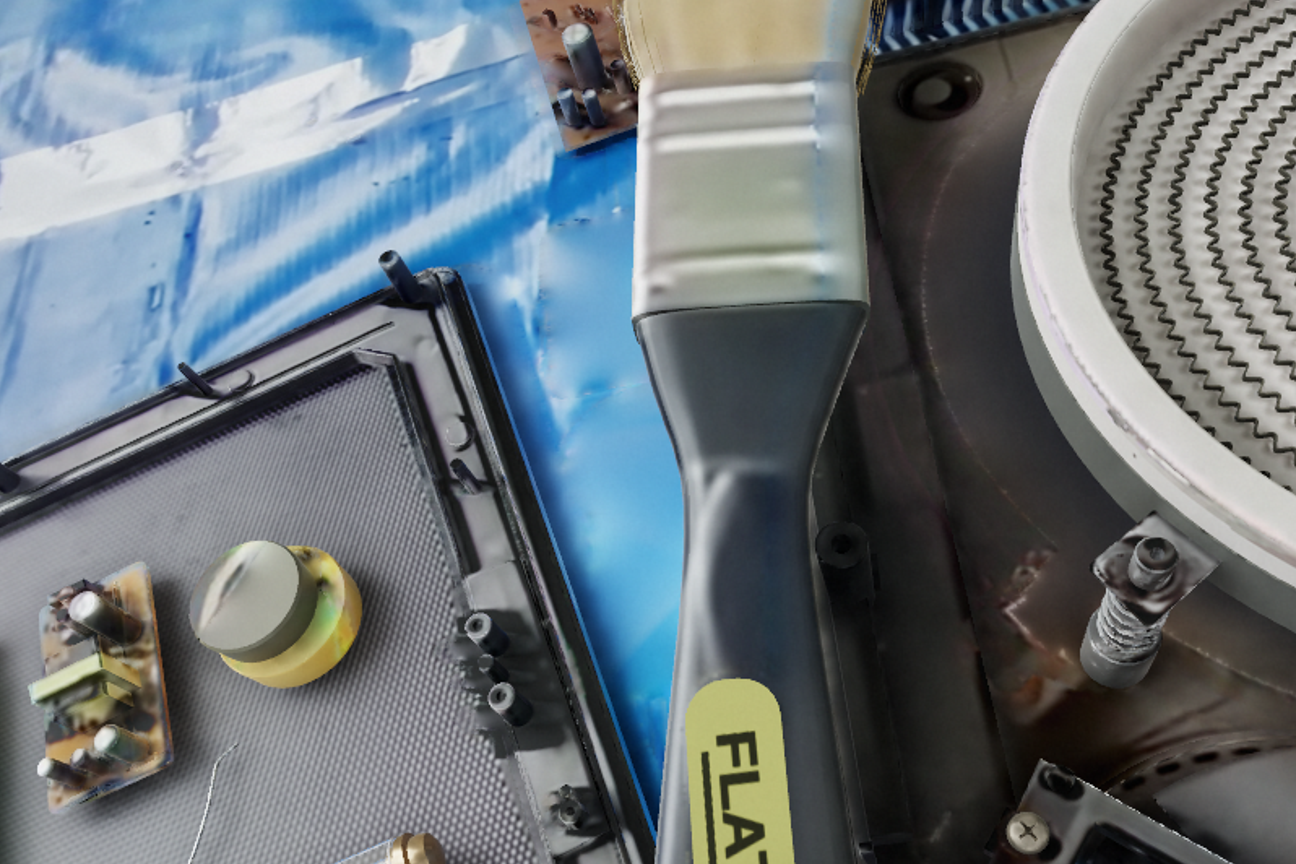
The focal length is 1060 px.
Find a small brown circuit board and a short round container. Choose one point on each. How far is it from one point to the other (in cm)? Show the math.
Small brown circuit board: pixel (114, 656), depth ≈ 29.2 cm
Short round container: pixel (257, 609), depth ≈ 27.5 cm
Gap in the image plane ≈ 4.8 cm
Depth gap = 29.2 - 27.5 = 1.7 cm
Straight-line distance = sqrt(gap in the image plane^2 + depth gap^2) = sqrt(4.8^2 + 1.7^2) = 5.1 cm
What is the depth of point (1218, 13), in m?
0.26
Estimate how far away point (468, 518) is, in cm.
29.9
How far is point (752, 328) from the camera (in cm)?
11.6
